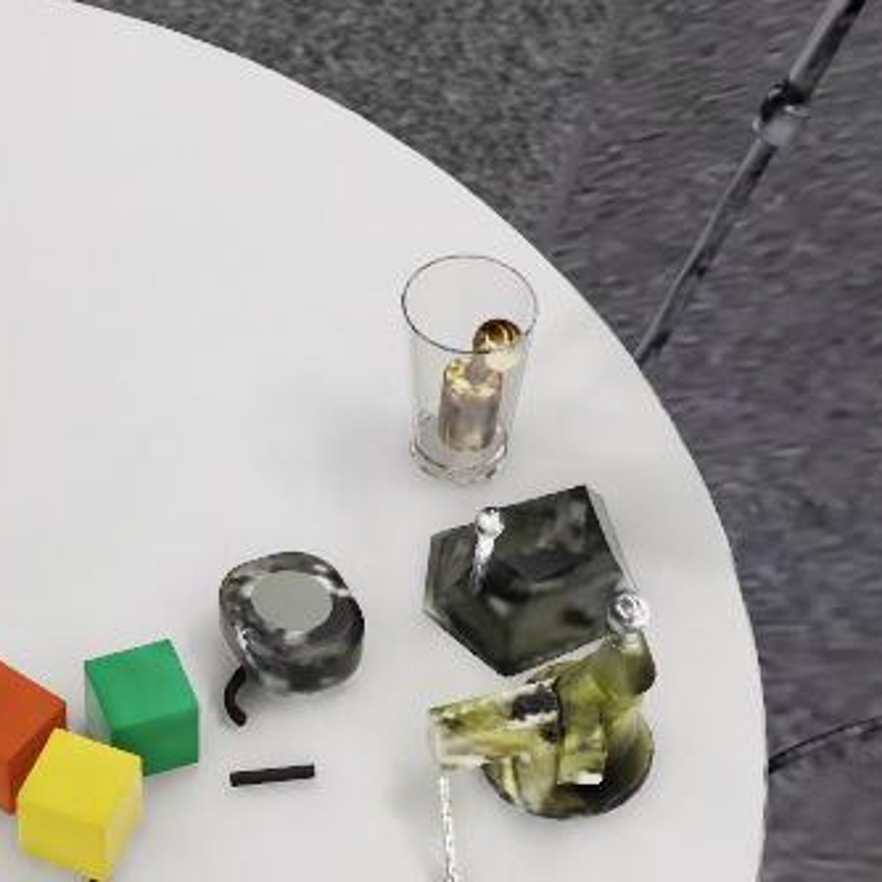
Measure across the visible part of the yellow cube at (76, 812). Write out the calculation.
True size ≈ 6.7 cm
Endpoints: (58, 865), (101, 745)
Size in the image = sqrt((101 - 58)^2 + (865 - 745)^2) = 127 px
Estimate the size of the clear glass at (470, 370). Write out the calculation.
True size ≈ 13.5 cm
Endpoints: (470, 253), (470, 483)
Size in the image = 483 - 253 = 230 px
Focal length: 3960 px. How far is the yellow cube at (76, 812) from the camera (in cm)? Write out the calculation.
Distance = focal length * true size / size in the image = 3960 * 6.7 / 127 = 208.9 cm
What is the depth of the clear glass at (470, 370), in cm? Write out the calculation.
Distance = focal length * true size / size in the image = 3960 * 13.5 / 230 = 232.4 cm
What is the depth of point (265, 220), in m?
2.418
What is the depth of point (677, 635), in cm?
217.6
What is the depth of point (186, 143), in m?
2.468
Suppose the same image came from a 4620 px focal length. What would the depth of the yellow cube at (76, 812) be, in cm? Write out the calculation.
Distance = focal length * true size / size in the image = 4620 * 6.7 / 127 = 243.7 cm
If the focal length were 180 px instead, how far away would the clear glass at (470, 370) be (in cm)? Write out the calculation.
Distance = focal length * true size / size in the image = 180 * 13.5 / 230 = 10.6 cm
